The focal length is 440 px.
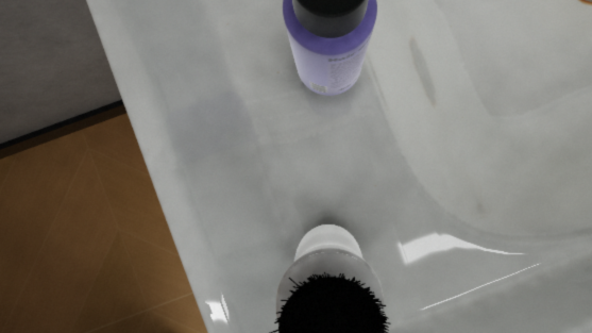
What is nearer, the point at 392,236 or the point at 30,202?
the point at 392,236

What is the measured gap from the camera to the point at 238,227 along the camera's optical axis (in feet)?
0.850

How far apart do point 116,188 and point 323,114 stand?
0.882 meters

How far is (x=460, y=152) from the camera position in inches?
13.05

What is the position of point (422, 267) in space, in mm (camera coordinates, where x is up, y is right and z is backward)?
(-64, 80, -271)

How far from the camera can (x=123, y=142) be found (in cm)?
105.1

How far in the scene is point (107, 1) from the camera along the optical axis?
252 mm

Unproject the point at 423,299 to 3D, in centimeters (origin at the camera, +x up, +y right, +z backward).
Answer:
(-8.4, 8.1, -27.0)

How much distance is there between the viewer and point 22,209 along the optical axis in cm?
106.3

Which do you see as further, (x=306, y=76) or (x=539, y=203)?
(x=539, y=203)

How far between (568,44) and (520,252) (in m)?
0.237

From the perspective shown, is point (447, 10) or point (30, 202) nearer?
point (447, 10)

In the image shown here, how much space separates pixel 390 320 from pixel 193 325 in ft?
2.786

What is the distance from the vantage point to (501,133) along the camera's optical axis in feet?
1.173

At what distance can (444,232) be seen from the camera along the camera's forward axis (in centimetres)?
27.1

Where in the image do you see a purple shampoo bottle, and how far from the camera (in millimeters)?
[324, 60], 196 millimeters

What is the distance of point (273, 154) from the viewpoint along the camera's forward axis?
281mm

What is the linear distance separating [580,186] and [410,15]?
0.187 m
